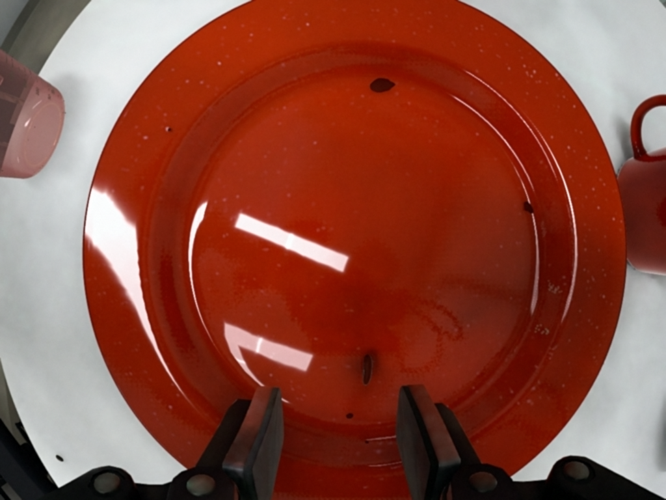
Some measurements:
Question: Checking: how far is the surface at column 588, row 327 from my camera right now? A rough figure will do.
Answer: The z-distance from the camera to the surface at column 588, row 327 is 11 cm.

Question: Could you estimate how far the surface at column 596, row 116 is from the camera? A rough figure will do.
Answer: The z-distance from the camera to the surface at column 596, row 116 is 14 cm.

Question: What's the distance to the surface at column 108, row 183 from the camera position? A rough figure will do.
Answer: Relative to the camera, the surface at column 108, row 183 sits at a depth of 11 cm.

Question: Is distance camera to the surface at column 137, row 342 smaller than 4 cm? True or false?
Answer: False

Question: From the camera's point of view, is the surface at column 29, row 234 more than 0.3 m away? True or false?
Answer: False

